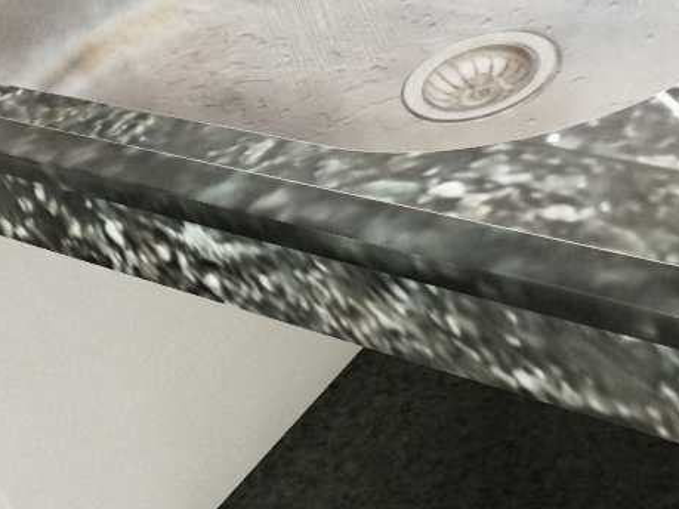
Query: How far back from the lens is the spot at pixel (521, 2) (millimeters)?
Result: 866 millimeters
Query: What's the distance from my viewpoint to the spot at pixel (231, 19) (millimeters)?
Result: 989 millimeters
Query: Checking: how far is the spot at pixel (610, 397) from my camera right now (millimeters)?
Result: 385 millimeters
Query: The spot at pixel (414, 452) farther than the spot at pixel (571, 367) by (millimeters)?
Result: 829 millimeters
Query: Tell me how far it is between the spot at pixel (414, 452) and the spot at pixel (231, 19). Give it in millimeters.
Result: 441 millimeters
